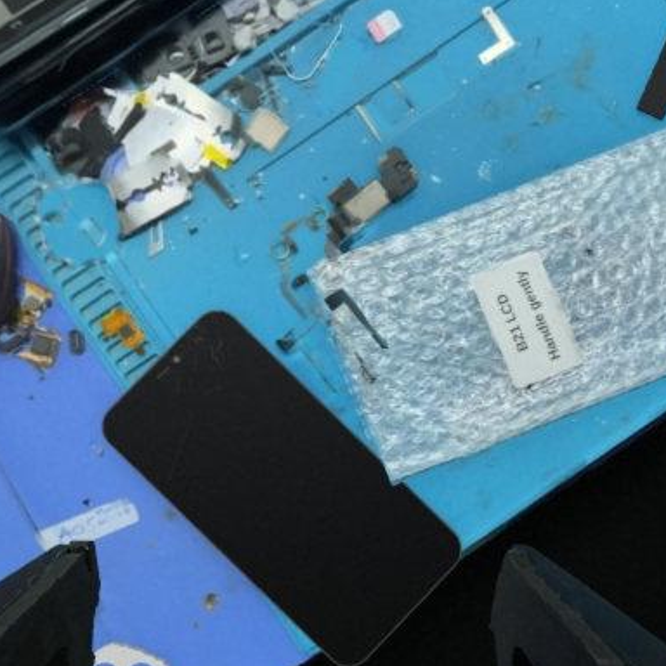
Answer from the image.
Compare the bubble wrap bag at (x=472, y=299) and the surface at (x=115, y=54): which is nearer the fingertips?
The bubble wrap bag at (x=472, y=299)
lateral offset of the black phone screen at (x=215, y=446) from the gripper fingers?
4 centimetres left
For alignment with the surface at (x=110, y=425), what lateral step should the arm take?
8 centimetres left
Is the separation between the surface at (x=125, y=231) and the tool tip below 36 centimetres? Reply YES or NO.
YES
Forward gap along the tool axis between gripper tips and the black phone screen at (x=215, y=446)?
Approx. 15 centimetres
